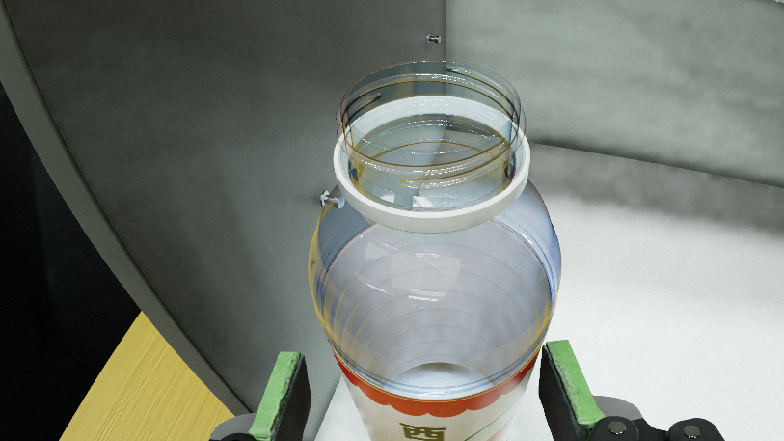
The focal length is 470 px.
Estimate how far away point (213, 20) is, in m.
0.108
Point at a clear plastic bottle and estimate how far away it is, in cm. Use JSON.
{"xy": [447, 313], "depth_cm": 8.9}
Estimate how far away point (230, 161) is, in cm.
12.8
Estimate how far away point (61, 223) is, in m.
0.808
